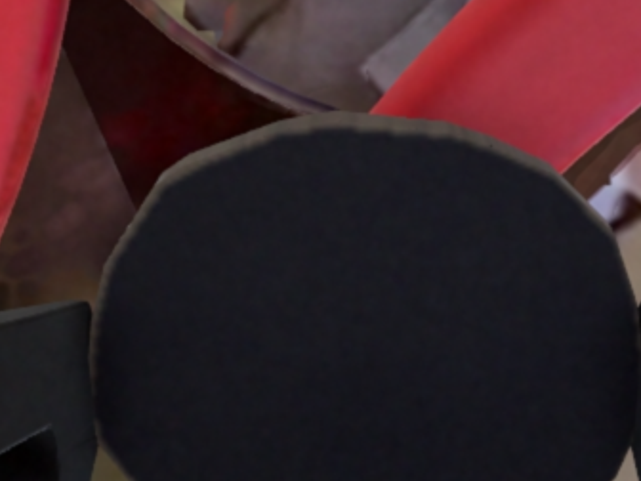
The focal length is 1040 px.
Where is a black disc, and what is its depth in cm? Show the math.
Location: (424, 390)
Opposite edges: (89, 333), (638, 386)
Size in pixels = sqrt((638 - 89)**2 + (386 - 333)**2) = 552 px
Real size ~ 5.3 cm
Distance = focal length * real size / size in pixels = 1040 * 5.3 / 552 = 10.0 cm
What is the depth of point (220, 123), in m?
0.383
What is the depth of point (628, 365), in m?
0.100
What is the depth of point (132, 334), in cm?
9.9
